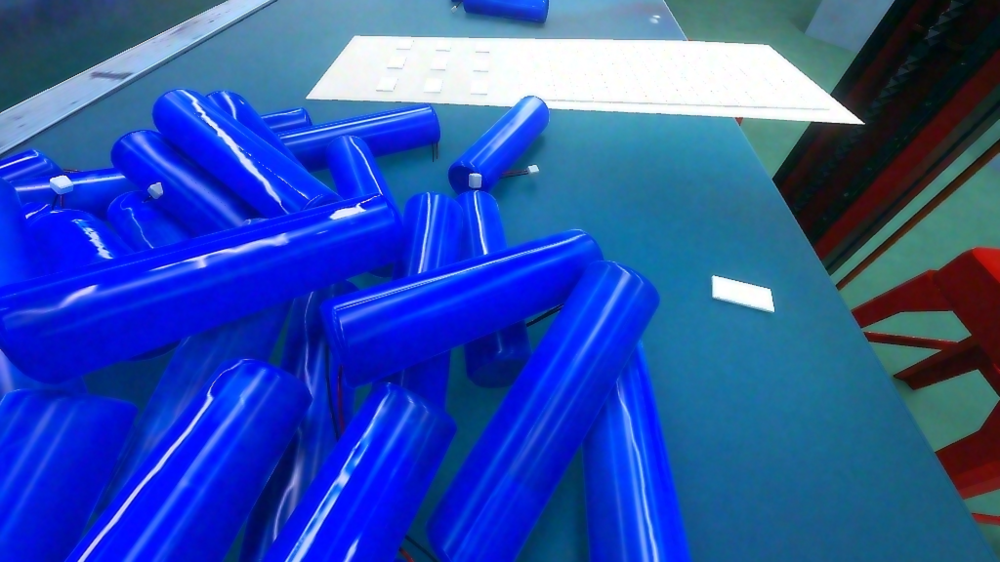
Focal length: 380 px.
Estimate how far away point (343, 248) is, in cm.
8.4
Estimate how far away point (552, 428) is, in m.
0.072
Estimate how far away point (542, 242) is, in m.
0.095
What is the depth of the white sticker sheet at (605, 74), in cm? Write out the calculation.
True size: about 31.1 cm
Edge pixels: (333, 62), (816, 84)
Size in the image = sqrt((816 - 333)^2 + (84 - 62)^2) = 484 px
Distance = focal length * true size / size in the image = 380 * 31.1 / 484 = 24.4 cm
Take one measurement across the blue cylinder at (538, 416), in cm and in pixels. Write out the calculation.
True size: about 1.8 cm
Edge pixels: (504, 397), (582, 440)
Size in the image = sqrt((582 - 504)^2 + (440 - 397)^2) = 89 px
